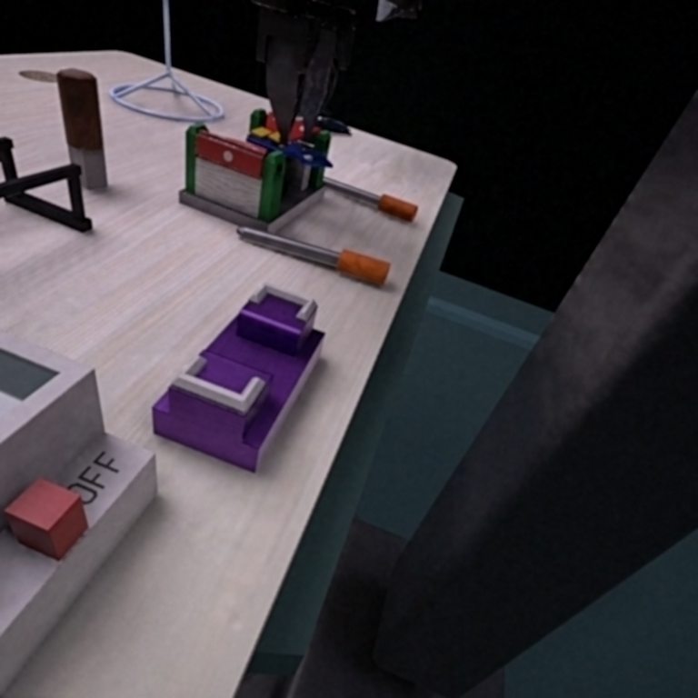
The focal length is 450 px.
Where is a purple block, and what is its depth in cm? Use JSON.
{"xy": [243, 415], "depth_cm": 17.7}
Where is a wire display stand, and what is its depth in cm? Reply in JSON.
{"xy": [117, 95], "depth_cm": 54.0}
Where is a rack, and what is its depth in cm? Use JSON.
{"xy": [16, 198], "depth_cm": 31.1}
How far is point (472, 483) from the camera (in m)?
0.35
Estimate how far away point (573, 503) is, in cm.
25.9
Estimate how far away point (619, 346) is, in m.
0.21
